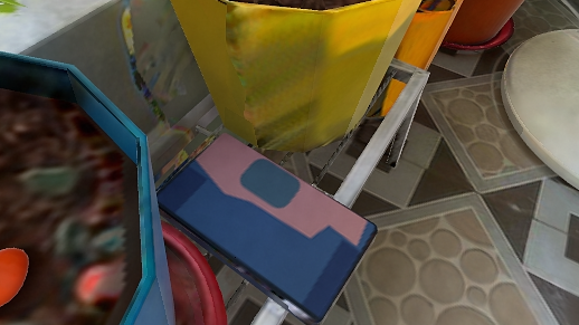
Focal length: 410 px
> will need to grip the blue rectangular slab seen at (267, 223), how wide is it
The blue rectangular slab seen at (267, 223) has a width of 8.4cm.
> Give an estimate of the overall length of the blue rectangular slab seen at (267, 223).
The overall length of the blue rectangular slab seen at (267, 223) works out to 15.3cm.
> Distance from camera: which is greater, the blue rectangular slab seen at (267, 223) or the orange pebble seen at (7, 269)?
Comparing how far the blue rectangular slab seen at (267, 223) and the orange pebble seen at (7, 269) are from the camera, the farther is the blue rectangular slab.
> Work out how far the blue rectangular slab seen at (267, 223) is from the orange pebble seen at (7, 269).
Measured point to point, the blue rectangular slab seen at (267, 223) and the orange pebble seen at (7, 269) are 18.3cm apart.
